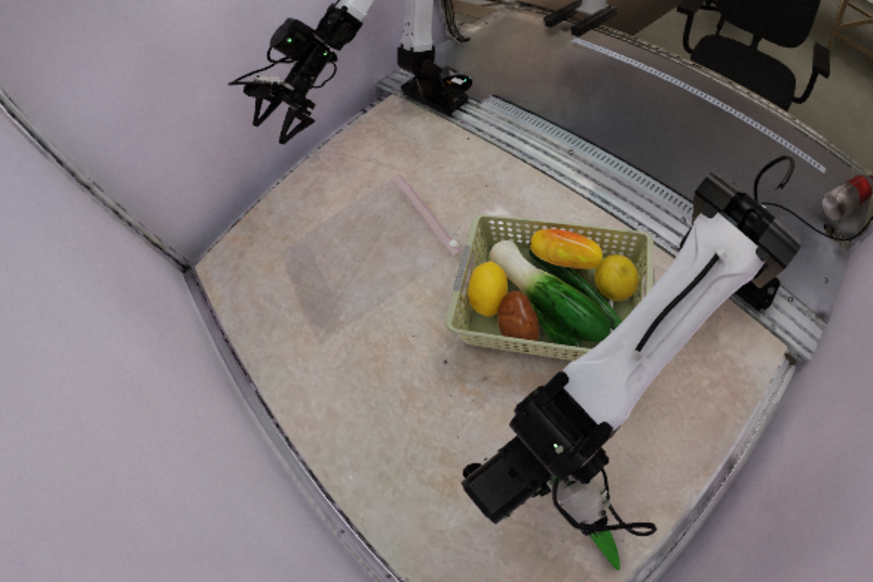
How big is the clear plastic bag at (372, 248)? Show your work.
Real span ≈ 31.0 cm
Edges: (297, 299), (430, 210)
Span in pixels = √((430 − 297)² + (299 − 210)²) = 160 px
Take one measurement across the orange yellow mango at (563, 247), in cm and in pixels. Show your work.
Real span ≈ 11.8 cm
Edges: (530, 241), (602, 256)
Span in pixels = √((602 − 530)² + (256 − 241)²) = 74 px
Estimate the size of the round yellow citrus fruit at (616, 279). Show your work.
Real span ≈ 7.1 cm
Edges: (616, 255), (616, 301)
Span in pixels = 301 − 255 = 46 px
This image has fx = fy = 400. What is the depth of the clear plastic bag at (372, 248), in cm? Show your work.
Distance = focal length × real span ÷ span in pixels = 400 × 31.0 ÷ 160 = 77.5 cm
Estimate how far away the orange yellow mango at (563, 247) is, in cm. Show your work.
Distance = focal length × real span ÷ span in pixels = 400 × 11.8 ÷ 74 = 63.8 cm
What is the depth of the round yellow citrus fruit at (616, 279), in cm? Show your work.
Distance = focal length × real span ÷ span in pixels = 400 × 7.1 ÷ 46 = 61.7 cm
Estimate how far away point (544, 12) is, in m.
1.121
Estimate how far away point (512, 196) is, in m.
0.778
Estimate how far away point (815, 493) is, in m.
0.292
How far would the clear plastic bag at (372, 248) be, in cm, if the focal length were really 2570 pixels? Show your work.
Distance = focal length × real span ÷ span in pixels = 2570 × 31.0 ÷ 160 = 497.9 cm
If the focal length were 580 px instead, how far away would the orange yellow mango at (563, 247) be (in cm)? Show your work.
Distance = focal length × real span ÷ span in pixels = 580 × 11.8 ÷ 74 = 92.5 cm
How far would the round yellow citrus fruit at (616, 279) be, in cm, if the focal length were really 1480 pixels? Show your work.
Distance = focal length × real span ÷ span in pixels = 1480 × 7.1 ÷ 46 = 228.4 cm
